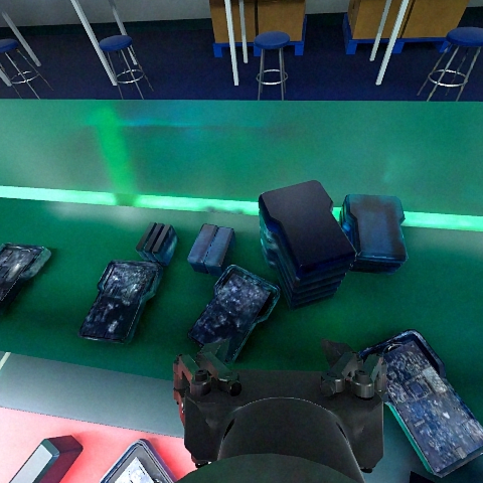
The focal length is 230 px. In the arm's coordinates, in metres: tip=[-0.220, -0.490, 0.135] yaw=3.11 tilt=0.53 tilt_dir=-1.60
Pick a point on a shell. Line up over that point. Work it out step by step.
Shell: pixel (319, 229)
Going straight down, the gripper lands at: (273, 363)
Offset right in the image ~ 0.064 m
Offset up in the image ~ 0.139 m
Image right, in the arm's axes = (cos(yaw), sin(yaw)) = (cos(3.11), sin(3.11)) = (-1.000, 0.032)
Image up, in the arm's axes = (-sin(yaw), cos(yaw)) = (-0.032, -1.000)
Move = offset right * image right + offset up * image up = 0.064 * (-1.000, 0.032) + 0.139 * (-0.032, -1.000) = (-0.068, -0.137) m
Target = tip + move = (-0.220, -0.490) + (-0.068, -0.137) = (-0.288, -0.627) m
Distance to move = sqrt((-0.068)**2 + (-0.137)**2) = 0.153 m
Lined up already (within 0.02 m)? 0.153 >= 0.02, so no
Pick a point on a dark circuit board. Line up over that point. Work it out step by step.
Dark circuit board: pixel (232, 312)
Going straight down, the gripper lands at: (273, 363)
Offset right in the image ~ -0.062 m
Offset up in the image ~ 0.072 m
Image right, in the arm's axes = (cos(yaw), sin(yaw)) = (cos(3.11), sin(3.11)) = (-1.000, 0.032)
Image up, in the arm's axes = (-sin(yaw), cos(yaw)) = (-0.032, -1.000)
Move = offset right * image right + offset up * image up = -0.062 * (-1.000, 0.032) + 0.072 * (-0.032, -1.000) = (0.060, -0.074) m
Target = tip + move = (-0.220, -0.490) + (0.060, -0.074) = (-0.160, -0.564) m
Distance to move = sqrt(0.060**2 + (-0.074)**2) = 0.095 m
Lined up already (within 0.02 m)? 0.095 >= 0.02, so no
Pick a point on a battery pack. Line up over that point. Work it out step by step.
Battery pack: pixel (204, 245)
Going straight down, the gripper lands at: (273, 363)
Offset right in the image ~ -0.117 m
Offset up in the image ~ 0.188 m
Image right, in the arm's axes = (cos(yaw), sin(yaw)) = (cos(3.11), sin(3.11)) = (-1.000, 0.032)
Image up, in the arm's axes = (-sin(yaw), cos(yaw)) = (-0.032, -1.000)
Move = offset right * image right + offset up * image up = -0.117 * (-1.000, 0.032) + 0.188 * (-0.032, -1.000) = (0.111, -0.192) m
Target = tip + move = (-0.220, -0.490) + (0.111, -0.192) = (-0.109, -0.682) m
Distance to move = sqrt(0.111**2 + (-0.192)**2) = 0.222 m
Lined up already (within 0.02 m)? 0.222 >= 0.02, so no
